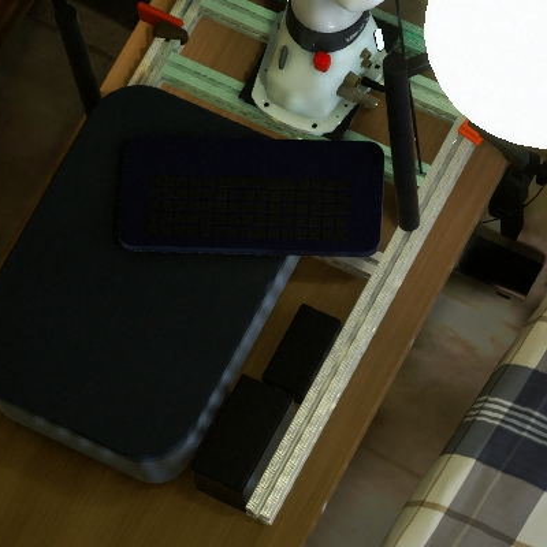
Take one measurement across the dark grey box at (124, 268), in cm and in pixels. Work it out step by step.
Real span ~ 36.5 cm
Edges: (30, 218), (255, 340)
Span in the image = sqrt((255 - 30)**2 + (340 - 218)**2) = 256 px
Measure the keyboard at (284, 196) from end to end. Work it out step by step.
Real span ~ 37.0 cm
Edges: (120, 192), (382, 199)
Span in the image = sqrt((382 - 120)**2 + (199 - 192)**2) = 262 px
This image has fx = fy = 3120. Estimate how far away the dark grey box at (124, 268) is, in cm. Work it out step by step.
Depth = focal length * real span / span in the image = 3120 * 36.5 / 256 = 444.8 cm
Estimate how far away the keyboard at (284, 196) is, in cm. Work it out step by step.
Depth = focal length * real span / span in the image = 3120 * 37.0 / 262 = 440.6 cm
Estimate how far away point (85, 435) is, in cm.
431.2
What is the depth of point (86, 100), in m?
4.596
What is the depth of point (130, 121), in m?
4.486
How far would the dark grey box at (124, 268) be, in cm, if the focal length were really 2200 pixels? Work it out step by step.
Depth = focal length * real span / span in the image = 2200 * 36.5 / 256 = 313.7 cm
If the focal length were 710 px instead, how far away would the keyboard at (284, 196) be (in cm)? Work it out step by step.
Depth = focal length * real span / span in the image = 710 * 37.0 / 262 = 100.3 cm
